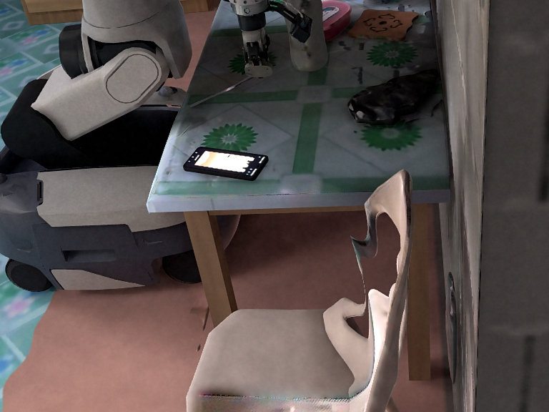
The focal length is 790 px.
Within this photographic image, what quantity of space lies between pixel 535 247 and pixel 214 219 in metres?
0.853

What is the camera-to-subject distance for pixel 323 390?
144.5cm

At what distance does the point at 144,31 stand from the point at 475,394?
1.192 metres

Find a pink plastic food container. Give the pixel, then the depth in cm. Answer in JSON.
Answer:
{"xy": [332, 33], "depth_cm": 193.2}

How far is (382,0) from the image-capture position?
2.059 meters

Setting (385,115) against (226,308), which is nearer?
(385,115)

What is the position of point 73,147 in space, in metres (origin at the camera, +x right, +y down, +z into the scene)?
(-0.539, -0.157, 2.121)

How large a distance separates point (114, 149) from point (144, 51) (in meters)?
0.419

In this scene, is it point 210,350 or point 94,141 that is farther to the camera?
point 94,141

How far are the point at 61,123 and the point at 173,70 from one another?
13.57 inches

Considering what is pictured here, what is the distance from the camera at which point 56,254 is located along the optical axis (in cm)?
209.8

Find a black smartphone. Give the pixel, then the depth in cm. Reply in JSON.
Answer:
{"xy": [208, 163], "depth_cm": 157.5}

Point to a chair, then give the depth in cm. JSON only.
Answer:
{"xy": [293, 369], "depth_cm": 149.2}

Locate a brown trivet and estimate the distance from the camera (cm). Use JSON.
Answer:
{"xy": [394, 30], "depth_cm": 192.0}

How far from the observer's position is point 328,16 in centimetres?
196.0

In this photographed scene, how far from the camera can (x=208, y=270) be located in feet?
5.617

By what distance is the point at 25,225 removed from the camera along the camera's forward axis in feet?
6.775

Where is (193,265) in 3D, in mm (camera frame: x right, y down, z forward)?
(-222, 161, 2158)

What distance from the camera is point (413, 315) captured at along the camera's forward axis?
5.662ft

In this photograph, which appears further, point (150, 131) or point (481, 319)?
point (150, 131)

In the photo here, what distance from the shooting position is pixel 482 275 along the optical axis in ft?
3.157
